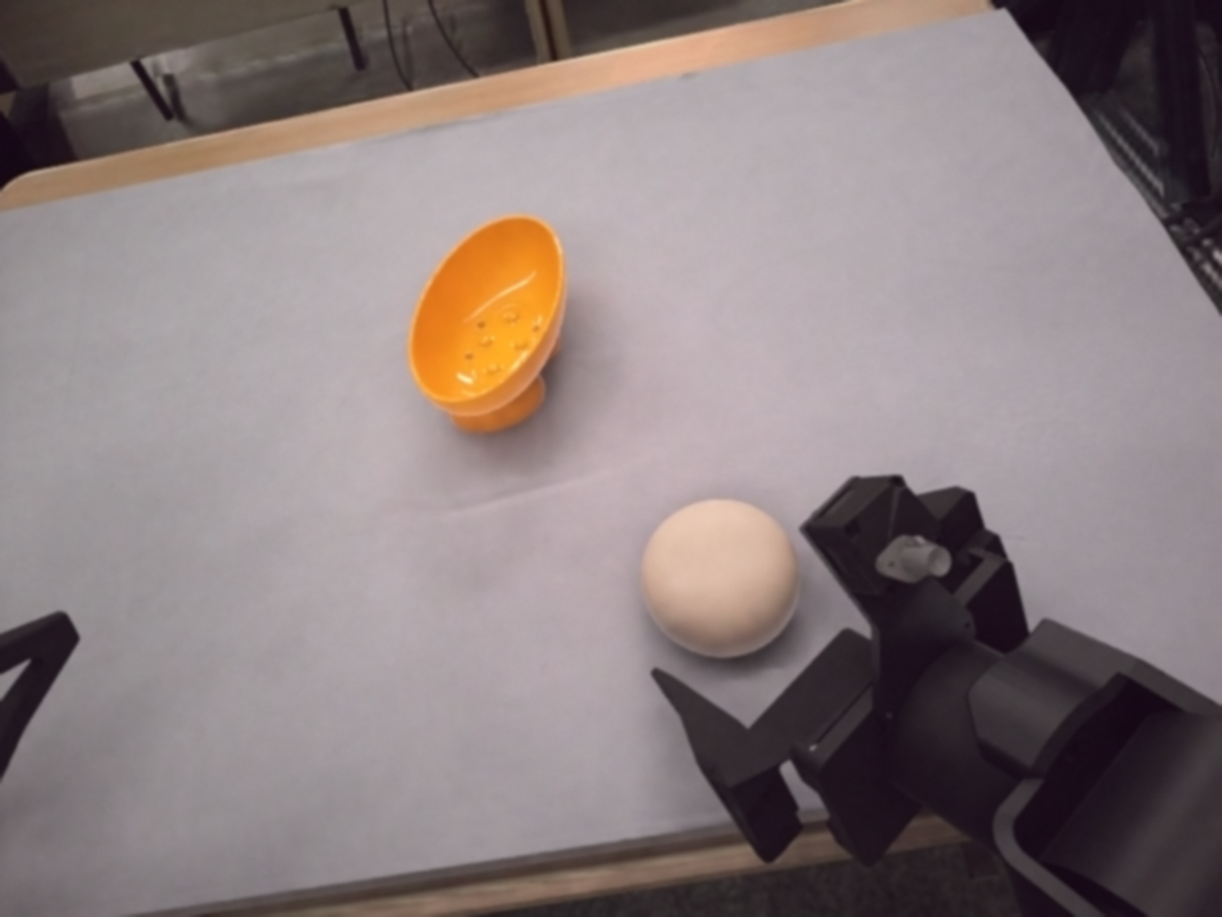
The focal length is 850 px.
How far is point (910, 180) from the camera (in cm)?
52.4
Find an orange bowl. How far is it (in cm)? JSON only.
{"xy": [462, 351], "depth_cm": 46.7}
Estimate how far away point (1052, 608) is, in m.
0.368
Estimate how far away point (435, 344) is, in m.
0.457
